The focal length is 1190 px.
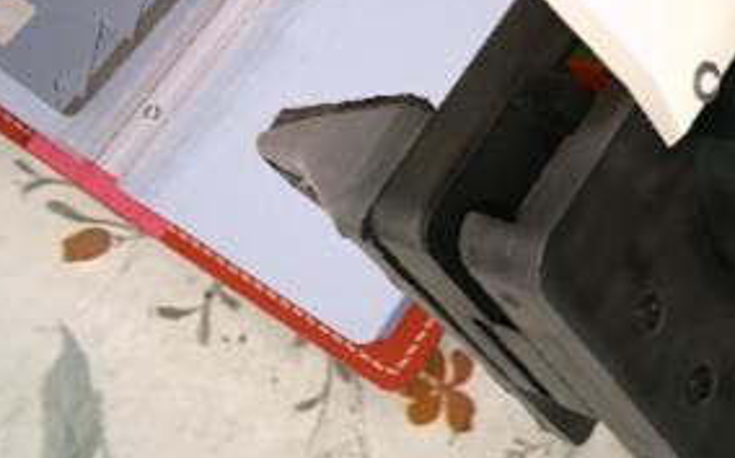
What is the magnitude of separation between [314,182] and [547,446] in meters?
0.09

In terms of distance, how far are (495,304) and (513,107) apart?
27mm

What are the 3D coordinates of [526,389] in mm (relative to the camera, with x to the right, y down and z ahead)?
(24, 24, 182)

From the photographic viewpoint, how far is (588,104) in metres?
0.15

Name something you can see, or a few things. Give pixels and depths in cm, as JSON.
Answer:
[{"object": "red card holder", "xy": [340, 14], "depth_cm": 25.6}]

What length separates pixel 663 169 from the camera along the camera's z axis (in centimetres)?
14.9

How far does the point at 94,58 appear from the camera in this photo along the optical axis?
256 millimetres

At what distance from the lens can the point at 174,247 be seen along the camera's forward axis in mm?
248

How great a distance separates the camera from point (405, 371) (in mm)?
239

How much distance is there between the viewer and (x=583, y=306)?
0.475 ft

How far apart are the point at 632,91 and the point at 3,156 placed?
0.527 ft

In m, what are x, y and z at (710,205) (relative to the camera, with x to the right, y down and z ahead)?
(0.044, -0.003, 0.154)

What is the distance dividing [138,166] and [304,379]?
0.06 meters

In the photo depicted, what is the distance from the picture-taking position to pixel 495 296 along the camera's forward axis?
152mm

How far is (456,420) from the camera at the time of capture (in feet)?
0.80
